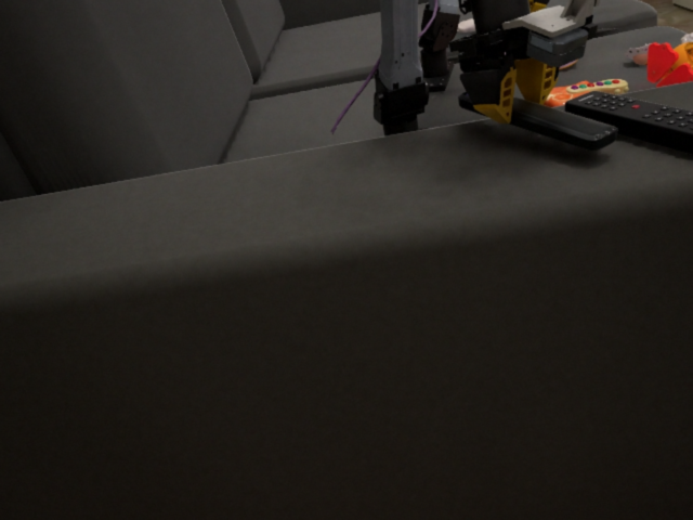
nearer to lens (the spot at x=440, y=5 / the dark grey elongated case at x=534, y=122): The dark grey elongated case at x=534, y=122.
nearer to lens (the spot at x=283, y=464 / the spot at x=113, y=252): The spot at x=113, y=252.
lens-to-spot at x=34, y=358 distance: 611 millimeters.
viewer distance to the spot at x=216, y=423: 662 millimeters.
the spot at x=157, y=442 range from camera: 680 millimeters.
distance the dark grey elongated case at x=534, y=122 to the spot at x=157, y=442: 551 millimeters.
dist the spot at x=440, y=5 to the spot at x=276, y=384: 1038 millimeters.
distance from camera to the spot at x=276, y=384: 630 millimeters.
